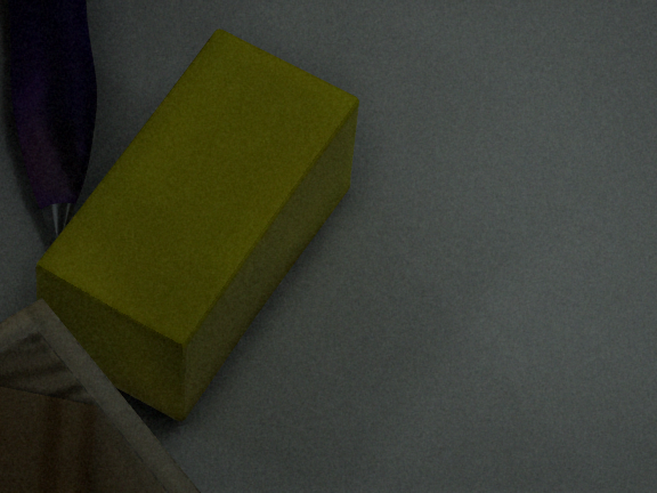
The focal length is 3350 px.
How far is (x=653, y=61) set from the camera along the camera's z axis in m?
0.629

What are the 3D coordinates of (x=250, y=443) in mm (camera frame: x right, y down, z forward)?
(-14, 34, 579)

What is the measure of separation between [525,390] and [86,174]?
87mm

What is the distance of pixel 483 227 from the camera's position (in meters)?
0.607

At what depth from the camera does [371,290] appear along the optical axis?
1.961ft

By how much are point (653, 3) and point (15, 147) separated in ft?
0.411

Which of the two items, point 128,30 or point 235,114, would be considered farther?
point 128,30

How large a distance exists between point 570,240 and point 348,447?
0.198 feet

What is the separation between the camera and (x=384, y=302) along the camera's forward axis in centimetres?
59.7

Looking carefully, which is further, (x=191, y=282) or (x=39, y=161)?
(x=39, y=161)

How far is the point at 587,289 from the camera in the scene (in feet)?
1.974

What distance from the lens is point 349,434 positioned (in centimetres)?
58.2

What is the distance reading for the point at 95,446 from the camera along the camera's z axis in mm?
521

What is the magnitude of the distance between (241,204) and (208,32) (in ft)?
0.208

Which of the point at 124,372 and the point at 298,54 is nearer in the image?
the point at 124,372

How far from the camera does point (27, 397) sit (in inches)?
20.16

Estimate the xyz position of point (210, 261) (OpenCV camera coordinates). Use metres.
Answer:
(-0.020, 0.003, 0.564)

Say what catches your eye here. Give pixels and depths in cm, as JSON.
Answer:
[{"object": "yellow block", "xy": [202, 251], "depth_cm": 56.5}, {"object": "purple pen", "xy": [48, 147], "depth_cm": 59.9}]
